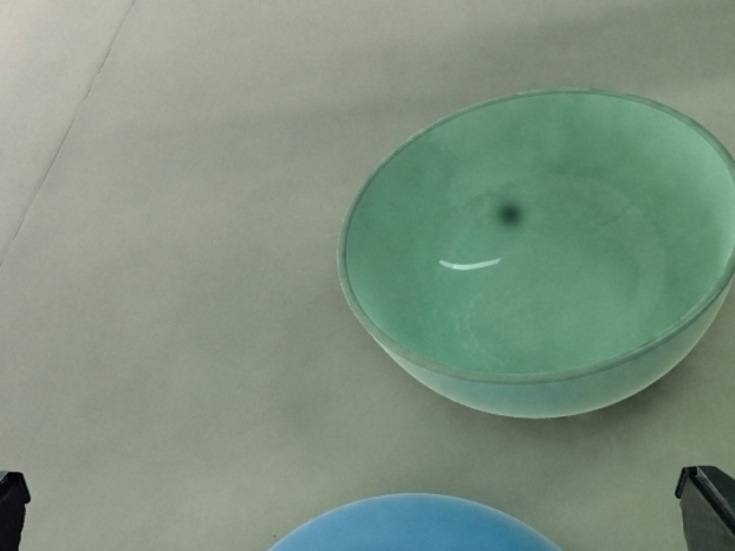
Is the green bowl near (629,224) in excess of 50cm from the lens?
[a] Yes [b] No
[b]
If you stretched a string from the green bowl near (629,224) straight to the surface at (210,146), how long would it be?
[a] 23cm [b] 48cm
[a]
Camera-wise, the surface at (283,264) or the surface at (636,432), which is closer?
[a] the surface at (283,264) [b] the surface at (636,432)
[b]
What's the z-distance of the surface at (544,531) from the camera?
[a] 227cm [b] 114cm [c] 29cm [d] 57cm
[c]
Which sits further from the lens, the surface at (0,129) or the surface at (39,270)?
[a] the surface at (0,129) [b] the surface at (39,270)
[a]
